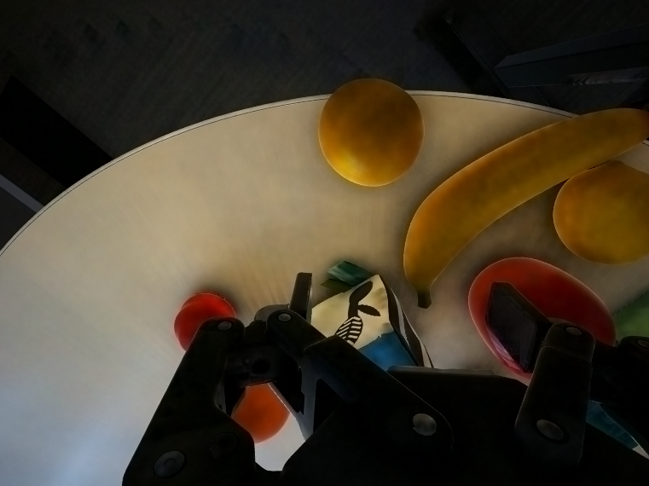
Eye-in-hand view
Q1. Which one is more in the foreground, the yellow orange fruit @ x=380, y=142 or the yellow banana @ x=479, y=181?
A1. yellow orange fruit

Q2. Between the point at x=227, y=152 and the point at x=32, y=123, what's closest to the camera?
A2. point at x=227, y=152

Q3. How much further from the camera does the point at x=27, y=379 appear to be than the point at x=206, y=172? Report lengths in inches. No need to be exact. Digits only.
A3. 3

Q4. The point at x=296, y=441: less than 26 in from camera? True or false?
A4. true

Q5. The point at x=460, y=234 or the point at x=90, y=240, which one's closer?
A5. point at x=460, y=234

